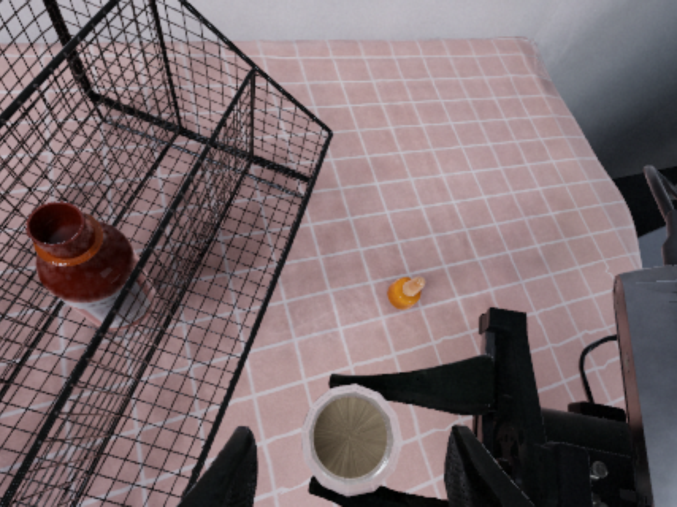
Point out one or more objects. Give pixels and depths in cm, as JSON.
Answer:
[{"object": "seasoning bottle", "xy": [357, 446], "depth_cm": 15.0}]

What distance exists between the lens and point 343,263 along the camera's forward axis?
16.60 inches

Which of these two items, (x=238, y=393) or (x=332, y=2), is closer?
(x=238, y=393)

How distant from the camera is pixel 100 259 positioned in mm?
218

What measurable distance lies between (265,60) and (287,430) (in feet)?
1.404

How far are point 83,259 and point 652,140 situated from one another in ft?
5.876

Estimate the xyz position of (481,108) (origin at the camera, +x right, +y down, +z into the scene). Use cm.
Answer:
(20.8, -21.1, 57.0)

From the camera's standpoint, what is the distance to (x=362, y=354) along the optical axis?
0.390 meters

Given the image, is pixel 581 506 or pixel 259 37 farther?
pixel 259 37

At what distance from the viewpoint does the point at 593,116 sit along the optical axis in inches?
41.51

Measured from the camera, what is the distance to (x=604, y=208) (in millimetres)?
558

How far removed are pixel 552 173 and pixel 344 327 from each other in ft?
1.275

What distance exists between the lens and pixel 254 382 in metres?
0.356

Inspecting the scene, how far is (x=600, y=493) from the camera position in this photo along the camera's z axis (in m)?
0.140

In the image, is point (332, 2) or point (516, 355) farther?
point (332, 2)

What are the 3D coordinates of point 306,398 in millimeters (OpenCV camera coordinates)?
(-29, 134, 362)

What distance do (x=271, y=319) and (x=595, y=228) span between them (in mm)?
458

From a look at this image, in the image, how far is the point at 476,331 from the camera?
0.432 m
